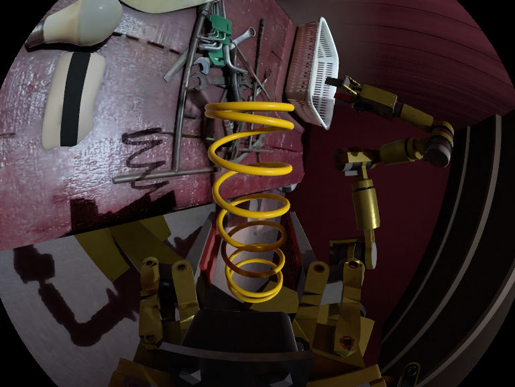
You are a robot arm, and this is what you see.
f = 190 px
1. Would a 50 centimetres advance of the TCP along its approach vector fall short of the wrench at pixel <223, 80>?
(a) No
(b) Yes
a
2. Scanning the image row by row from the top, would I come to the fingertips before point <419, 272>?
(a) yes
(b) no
a
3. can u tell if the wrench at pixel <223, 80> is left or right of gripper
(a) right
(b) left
b
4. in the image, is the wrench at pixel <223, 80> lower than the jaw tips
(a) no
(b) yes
a
